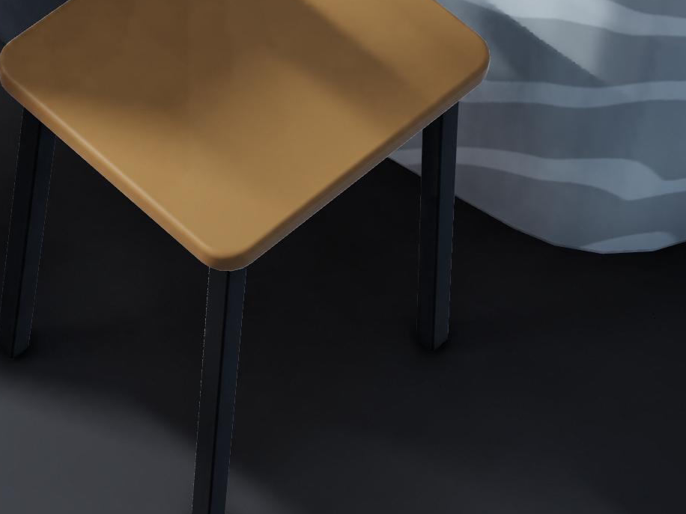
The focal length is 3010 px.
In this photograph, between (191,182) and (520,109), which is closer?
(191,182)

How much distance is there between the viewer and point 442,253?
2863 millimetres

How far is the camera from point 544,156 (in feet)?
9.744

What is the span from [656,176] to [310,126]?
524 mm

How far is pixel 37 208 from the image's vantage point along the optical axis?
9.048 ft

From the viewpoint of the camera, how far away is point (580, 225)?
3.041m

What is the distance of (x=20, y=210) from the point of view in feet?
9.060

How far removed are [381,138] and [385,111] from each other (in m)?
0.029

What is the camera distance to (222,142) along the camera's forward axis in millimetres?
2552

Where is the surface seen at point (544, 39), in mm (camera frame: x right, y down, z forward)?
(189, -205, 2835)

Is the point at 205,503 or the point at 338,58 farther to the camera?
the point at 205,503

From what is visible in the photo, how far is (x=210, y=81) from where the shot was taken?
2588mm

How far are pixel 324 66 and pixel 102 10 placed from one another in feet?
0.657

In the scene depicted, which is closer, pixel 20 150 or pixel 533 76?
pixel 20 150

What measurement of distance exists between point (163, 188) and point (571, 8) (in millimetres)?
479

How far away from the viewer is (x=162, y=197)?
2515 millimetres

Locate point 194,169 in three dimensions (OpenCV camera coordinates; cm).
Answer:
(-12.5, -7.4, 253.4)

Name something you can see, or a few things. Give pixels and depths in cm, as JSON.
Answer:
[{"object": "stool", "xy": [242, 67], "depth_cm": 259.9}]
